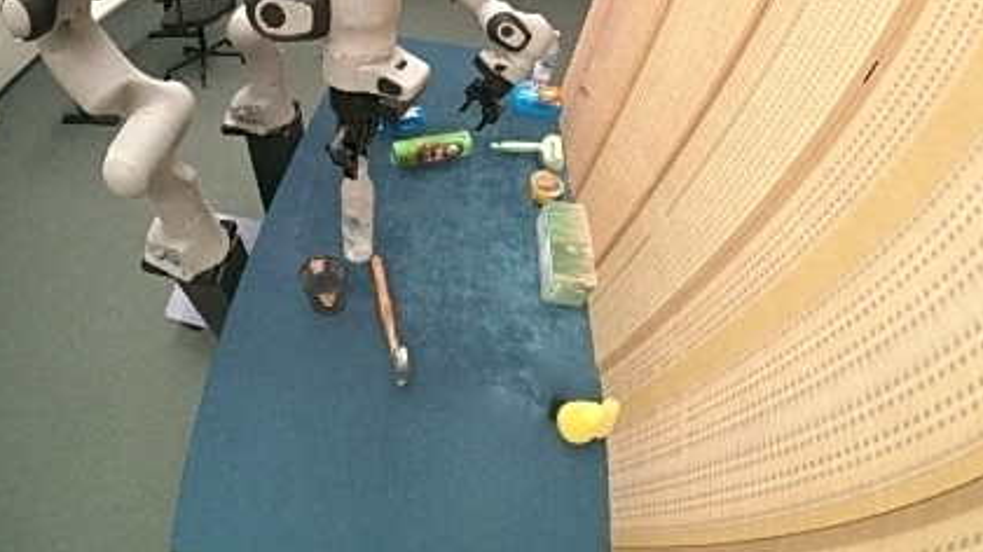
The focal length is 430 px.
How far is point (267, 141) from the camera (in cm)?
115.6
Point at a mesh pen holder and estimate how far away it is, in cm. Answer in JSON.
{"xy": [321, 272], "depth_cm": 85.0}
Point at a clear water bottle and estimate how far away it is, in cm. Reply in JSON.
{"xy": [356, 239], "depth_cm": 72.8}
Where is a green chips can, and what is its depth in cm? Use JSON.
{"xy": [443, 150], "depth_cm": 113.0}
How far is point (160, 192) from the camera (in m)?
0.609
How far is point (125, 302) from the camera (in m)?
1.417
